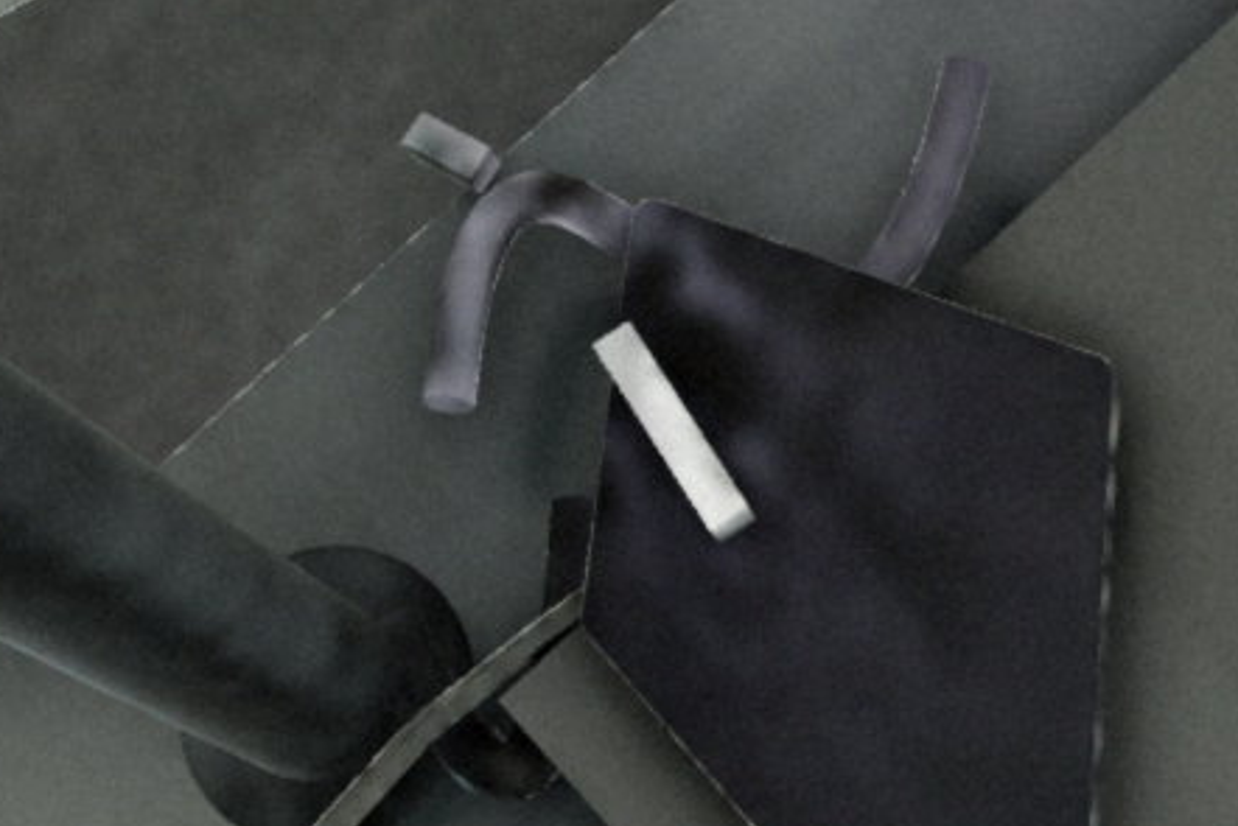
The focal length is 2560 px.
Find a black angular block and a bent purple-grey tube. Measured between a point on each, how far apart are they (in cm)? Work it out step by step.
Black angular block: at (813, 679), depth ~ 44.3 cm
Bent purple-grey tube: at (494, 231), depth ~ 48.6 cm
Offset across the image ~ 10.1 cm
Depth offset = 48.6 - 44.3 = 4.3 cm
Straight-line distance = sqrt(offset across the image**2 + depth offset**2) = sqrt(10.1**2 + 4.3**2) = 11.0 cm
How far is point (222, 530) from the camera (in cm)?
41.6
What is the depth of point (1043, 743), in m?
0.431
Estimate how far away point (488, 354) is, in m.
0.514
